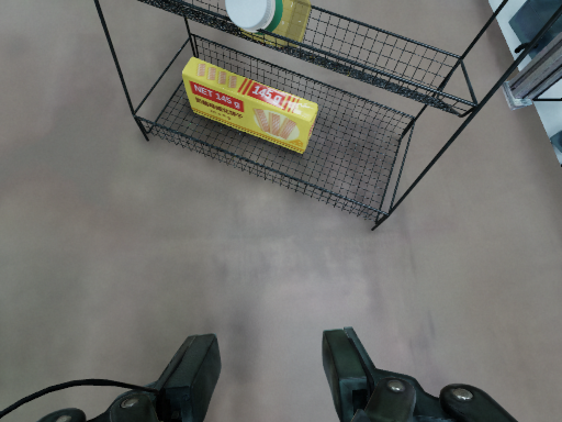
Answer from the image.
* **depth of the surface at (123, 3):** 58.2 cm
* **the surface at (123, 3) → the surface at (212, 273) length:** 56.3 cm
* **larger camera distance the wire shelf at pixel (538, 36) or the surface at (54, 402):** The surface at (54, 402)
